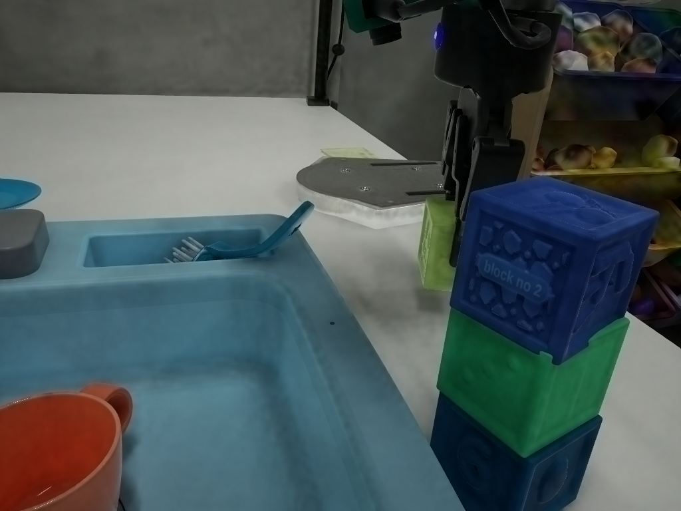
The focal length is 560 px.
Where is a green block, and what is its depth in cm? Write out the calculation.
Pixel: (508, 381)
Endpoints: (437, 379), (607, 389)
Span in the image = √((607 - 437)² + (389 - 379)²) = 170 px
Actual span ≈ 7.5 cm
Distance from the camera = focal length × actual span / span in the image = 560 × 7.5 / 170 = 24.7 cm
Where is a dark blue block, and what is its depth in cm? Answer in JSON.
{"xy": [541, 247], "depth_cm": 20.6}
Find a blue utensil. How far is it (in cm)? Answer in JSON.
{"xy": [297, 217], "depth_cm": 27.4}
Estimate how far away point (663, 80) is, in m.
1.12
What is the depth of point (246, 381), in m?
0.29
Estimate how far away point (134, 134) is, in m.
0.85
